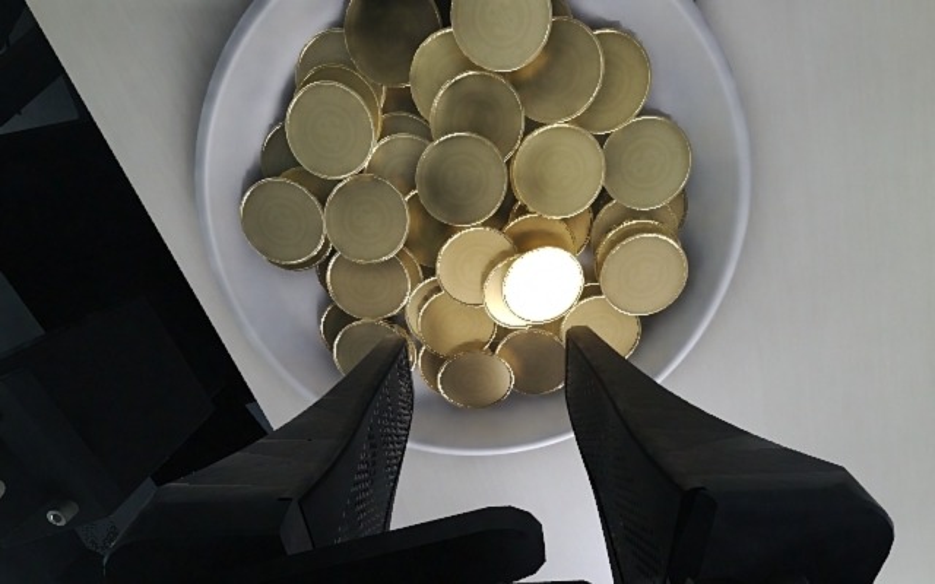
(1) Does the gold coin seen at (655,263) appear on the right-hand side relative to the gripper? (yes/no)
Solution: yes
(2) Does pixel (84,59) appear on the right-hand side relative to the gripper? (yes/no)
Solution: no
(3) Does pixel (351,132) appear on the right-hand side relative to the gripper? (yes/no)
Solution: no
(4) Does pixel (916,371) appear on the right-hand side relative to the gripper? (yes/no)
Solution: yes
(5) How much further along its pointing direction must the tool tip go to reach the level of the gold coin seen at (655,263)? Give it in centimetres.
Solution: Estimated 6 cm.
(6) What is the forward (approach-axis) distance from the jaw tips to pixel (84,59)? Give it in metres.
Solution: 0.08 m or so.
